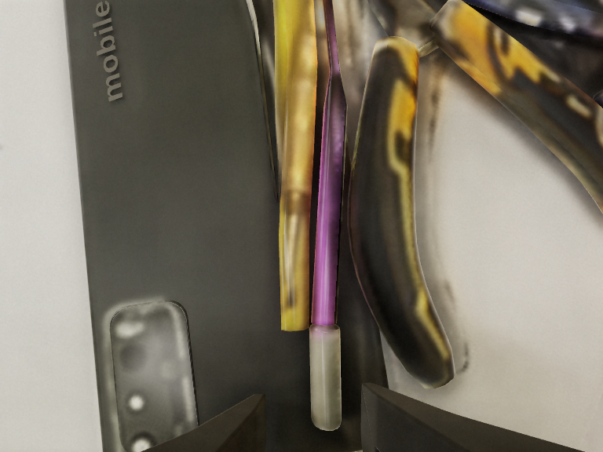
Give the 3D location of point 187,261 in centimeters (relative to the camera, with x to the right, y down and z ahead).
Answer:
(-3.0, 1.0, 8.9)

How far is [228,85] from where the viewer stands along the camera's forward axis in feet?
0.308

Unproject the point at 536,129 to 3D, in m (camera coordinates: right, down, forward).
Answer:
(0.062, -0.026, 0.088)

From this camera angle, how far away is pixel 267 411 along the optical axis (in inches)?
3.34

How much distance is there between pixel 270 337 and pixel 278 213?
0.033 meters

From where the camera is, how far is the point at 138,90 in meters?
0.094

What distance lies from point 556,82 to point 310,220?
7.1 centimetres

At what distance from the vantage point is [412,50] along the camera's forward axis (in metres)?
0.086

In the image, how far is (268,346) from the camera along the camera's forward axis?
0.284 feet

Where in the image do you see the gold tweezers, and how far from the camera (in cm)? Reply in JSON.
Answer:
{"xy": [294, 143], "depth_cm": 8.5}

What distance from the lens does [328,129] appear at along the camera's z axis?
8.7 centimetres

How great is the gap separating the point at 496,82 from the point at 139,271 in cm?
10.6

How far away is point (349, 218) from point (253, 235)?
0.086 ft

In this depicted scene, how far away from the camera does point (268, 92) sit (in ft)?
0.307

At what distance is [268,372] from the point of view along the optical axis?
0.282 feet

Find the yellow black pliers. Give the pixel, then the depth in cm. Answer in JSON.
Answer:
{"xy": [396, 103], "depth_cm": 8.2}
